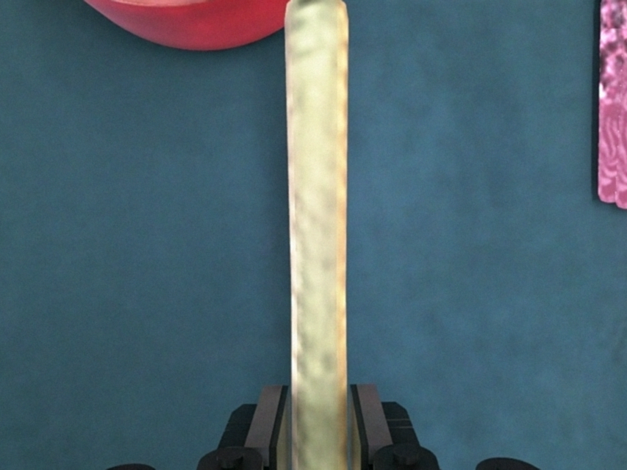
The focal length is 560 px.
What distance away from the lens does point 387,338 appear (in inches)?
7.72

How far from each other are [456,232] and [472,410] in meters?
0.064

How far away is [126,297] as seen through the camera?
0.642 ft

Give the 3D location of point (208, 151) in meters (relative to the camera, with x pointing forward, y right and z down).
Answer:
(0.190, -0.035, -0.028)

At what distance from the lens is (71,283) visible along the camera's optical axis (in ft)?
0.642

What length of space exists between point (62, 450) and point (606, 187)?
0.685 feet

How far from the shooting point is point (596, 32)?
184 millimetres

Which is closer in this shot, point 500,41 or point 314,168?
point 314,168

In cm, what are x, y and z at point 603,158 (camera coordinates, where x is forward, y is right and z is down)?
(18.5, 9.7, -2.6)

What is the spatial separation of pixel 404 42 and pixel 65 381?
0.537 ft

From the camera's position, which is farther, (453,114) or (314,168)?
(453,114)

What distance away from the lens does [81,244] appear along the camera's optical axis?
0.194 metres

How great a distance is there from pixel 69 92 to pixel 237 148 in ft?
0.189

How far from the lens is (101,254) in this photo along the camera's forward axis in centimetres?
19.4

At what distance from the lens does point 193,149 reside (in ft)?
0.624

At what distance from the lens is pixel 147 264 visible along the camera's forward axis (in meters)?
0.194
